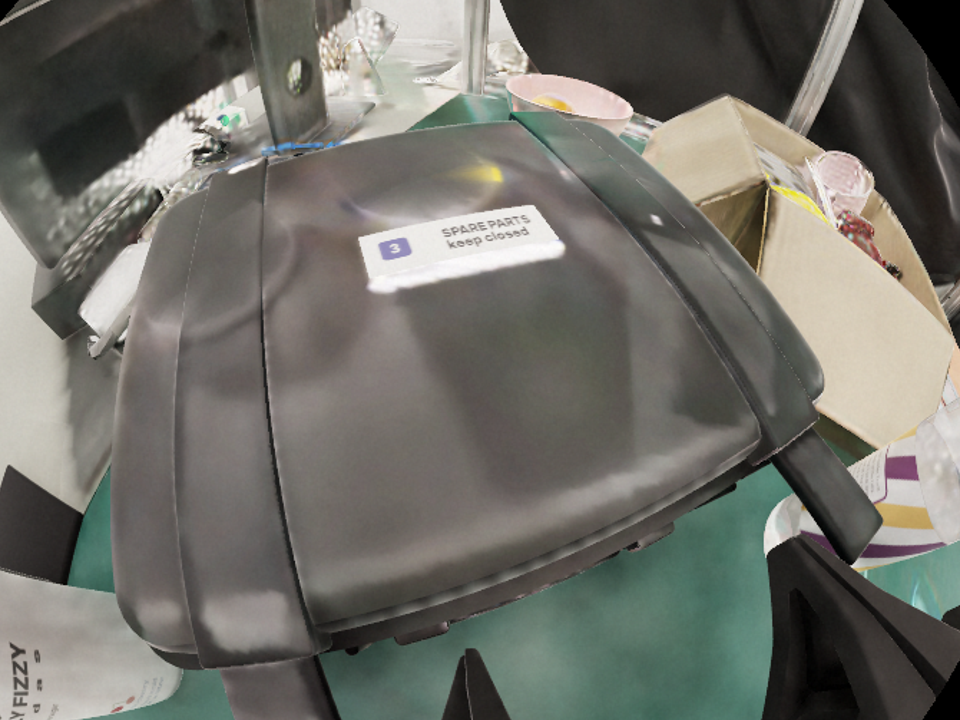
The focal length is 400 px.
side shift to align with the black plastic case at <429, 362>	left by 1.1 cm
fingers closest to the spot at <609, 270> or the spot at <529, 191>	the spot at <609, 270>
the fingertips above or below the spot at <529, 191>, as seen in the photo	below
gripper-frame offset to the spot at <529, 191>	right by 2.7 cm, then up by 13.4 cm, then forward by 9.6 cm
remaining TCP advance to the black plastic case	3.8 cm
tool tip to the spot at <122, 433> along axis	1.9 cm
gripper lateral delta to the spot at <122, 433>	left by 10.6 cm
